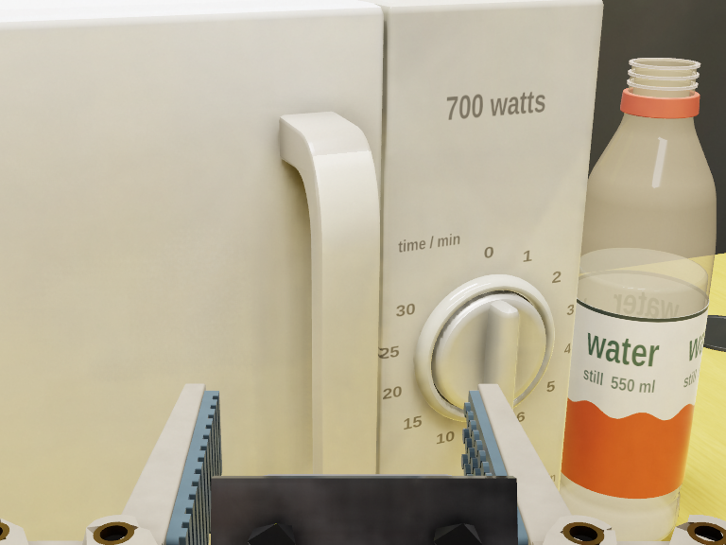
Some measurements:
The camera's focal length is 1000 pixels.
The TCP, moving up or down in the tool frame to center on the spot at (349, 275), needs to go 1.0 cm up.
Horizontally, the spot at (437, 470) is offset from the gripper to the right.
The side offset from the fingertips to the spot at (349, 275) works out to 0.3 cm right.
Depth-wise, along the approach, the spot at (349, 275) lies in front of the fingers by 6.8 cm.
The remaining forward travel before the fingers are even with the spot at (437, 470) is 11.9 cm.
